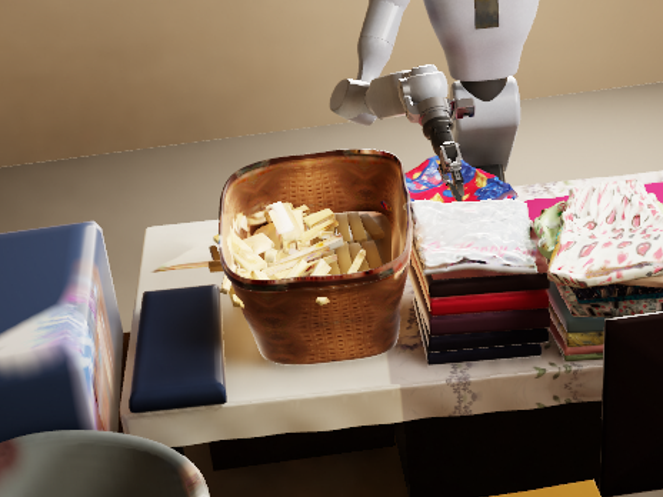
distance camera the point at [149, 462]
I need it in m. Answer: That's 2.60 m.
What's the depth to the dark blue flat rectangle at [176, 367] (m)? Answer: It's roughly 2.81 m from the lens.
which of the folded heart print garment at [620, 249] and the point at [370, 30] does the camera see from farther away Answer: The point at [370, 30] sits farther back.
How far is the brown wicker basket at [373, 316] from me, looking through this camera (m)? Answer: I'd say 2.77 m.
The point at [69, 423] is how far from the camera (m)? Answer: Looks like 2.63 m.
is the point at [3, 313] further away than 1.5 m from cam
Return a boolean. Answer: true
